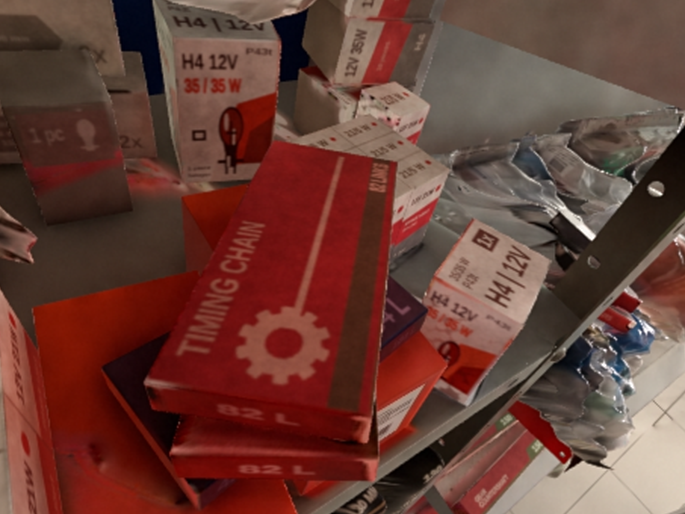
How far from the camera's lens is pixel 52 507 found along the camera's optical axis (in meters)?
0.14

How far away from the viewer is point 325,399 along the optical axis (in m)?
0.11

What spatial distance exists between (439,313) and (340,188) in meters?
0.07

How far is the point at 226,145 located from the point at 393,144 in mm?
111

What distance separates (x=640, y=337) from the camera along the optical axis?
14.75 inches

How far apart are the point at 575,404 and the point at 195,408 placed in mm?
326

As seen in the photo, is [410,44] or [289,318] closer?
[289,318]

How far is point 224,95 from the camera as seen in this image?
0.29m

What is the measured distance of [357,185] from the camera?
0.19m

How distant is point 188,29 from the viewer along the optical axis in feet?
0.87

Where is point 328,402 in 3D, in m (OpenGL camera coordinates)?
(-0.002, -0.037, -0.113)

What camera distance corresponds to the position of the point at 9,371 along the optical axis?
14.4 centimetres

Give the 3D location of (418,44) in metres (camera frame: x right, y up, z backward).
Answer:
(0.062, 0.159, -0.352)

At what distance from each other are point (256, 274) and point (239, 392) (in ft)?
0.14

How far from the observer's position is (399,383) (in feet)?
0.59
